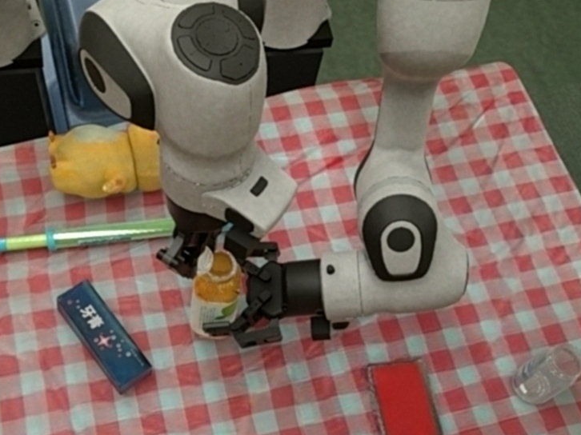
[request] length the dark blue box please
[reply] Maybe 16.6 centimetres.
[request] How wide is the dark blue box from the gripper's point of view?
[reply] Roughly 6.1 centimetres.
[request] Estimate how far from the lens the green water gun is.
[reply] The depth is 106.4 centimetres.
